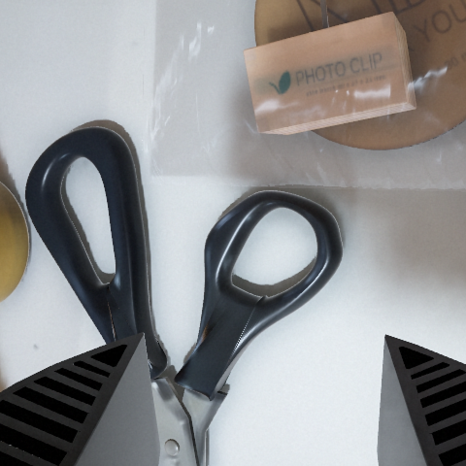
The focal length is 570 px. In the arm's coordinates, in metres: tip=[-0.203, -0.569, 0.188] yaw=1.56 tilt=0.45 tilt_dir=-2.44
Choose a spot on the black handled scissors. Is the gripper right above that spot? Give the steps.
Black handled scissors: pixel (204, 370)
Where the gripper would land: (371, 294)
Offset right in the image ≈ -0.054 m
Offset up in the image ≈ -0.027 m
Image right, in the arm's axes = (cos(yaw), sin(yaw)) = (cos(1.56), sin(1.56)) = (0.011, 1.000)
Image up, in the arm's axes = (-sin(yaw), cos(yaw)) = (-1.000, 0.011)
Move = offset right × image right + offset up × image up = -0.054 × (0.011, 1.000) + (-0.027) × (-1.000, 0.011) = (0.026, -0.054) m
Goal = tip + move = (-0.203, -0.569) + (0.026, -0.054) = (-0.177, -0.623) m
Length of the move = √(0.026² + (-0.054)²) = 0.060 m
Lined up (within 0.02 m)? 0.060 ≥ 0.02, so no
